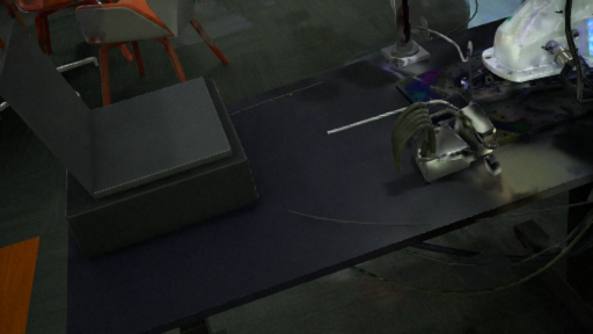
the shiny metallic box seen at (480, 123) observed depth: 43.8 inches
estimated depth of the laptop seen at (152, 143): 45.6 inches
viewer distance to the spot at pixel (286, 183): 46.2 inches
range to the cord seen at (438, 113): 46.1 inches
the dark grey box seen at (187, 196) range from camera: 43.1 inches
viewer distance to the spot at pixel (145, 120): 48.7 inches
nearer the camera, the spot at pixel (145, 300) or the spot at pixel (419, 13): the spot at pixel (145, 300)
